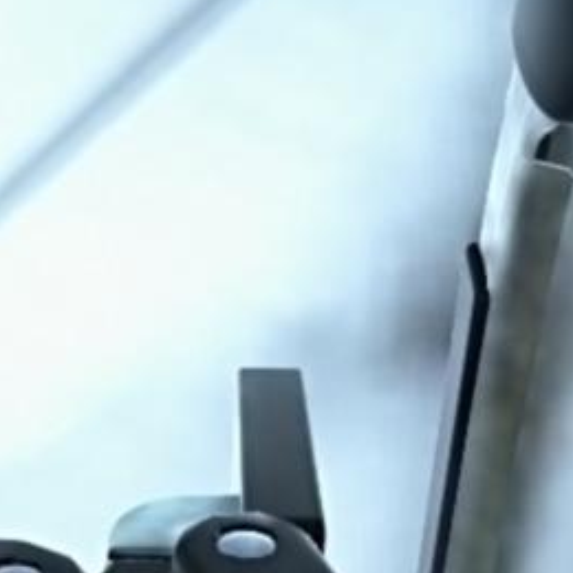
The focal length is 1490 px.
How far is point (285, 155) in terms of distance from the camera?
0.596 ft

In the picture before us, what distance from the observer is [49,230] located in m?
0.187

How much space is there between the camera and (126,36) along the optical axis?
16.6 cm

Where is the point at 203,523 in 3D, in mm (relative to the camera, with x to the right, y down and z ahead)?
(-7, 19, 124)

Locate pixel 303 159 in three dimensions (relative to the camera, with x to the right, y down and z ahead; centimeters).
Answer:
(0.2, -1.6, 18.2)

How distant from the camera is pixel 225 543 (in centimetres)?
12.1

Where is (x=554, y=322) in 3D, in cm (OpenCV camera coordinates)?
(3.5, 0.5, 19.8)

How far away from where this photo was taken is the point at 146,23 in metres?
0.165

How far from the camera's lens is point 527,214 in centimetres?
16.2

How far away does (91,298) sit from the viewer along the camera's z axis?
193mm

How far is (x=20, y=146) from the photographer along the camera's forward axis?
174 millimetres

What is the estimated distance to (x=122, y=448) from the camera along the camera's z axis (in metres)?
0.208
